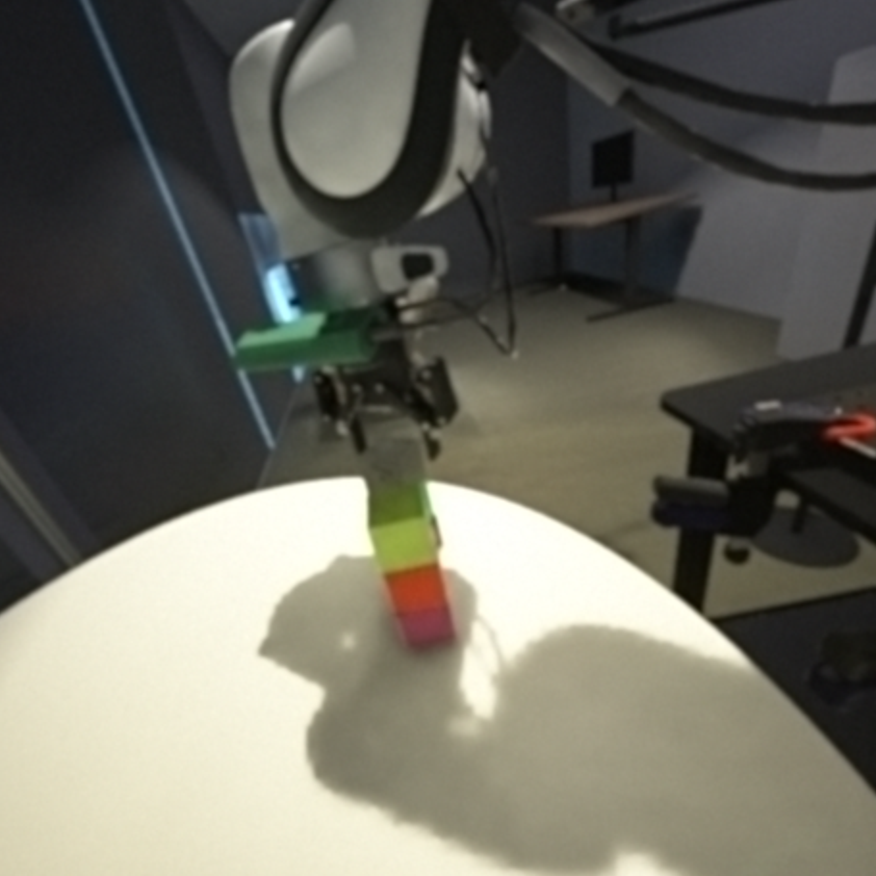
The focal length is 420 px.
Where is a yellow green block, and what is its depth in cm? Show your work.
Pixel: (391, 513)
Endpoints: (389, 489), (407, 567)
Size in pixels = sqrt((407 - 389)^2 + (567 - 489)^2) = 80 px
Physical size ≈ 7.0 cm
Depth = focal length * physical size / size in pixels = 420 * 7.0 / 80 = 36.8 cm
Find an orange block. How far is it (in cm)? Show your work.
Pixel: (424, 593)
Endpoints: (383, 578), (442, 564)
Size in pixels = sqrt((442 - 383)^2 + (578 - 564)^2) = 61 px
Physical size ≈ 5.3 cm
Depth = focal length * physical size / size in pixels = 420 * 5.3 / 61 = 36.5 cm
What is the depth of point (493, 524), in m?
0.540
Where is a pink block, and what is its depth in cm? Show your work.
Pixel: (432, 632)
Endpoints: (400, 631), (454, 620)
Size in pixels = sqrt((454 - 400)^2 + (631 - 620)^2) = 55 px
Physical size ≈ 5.3 cm
Depth = focal length * physical size / size in pixels = 420 * 5.3 / 55 = 40.5 cm
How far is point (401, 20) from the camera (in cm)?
17.3
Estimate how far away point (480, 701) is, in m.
0.358
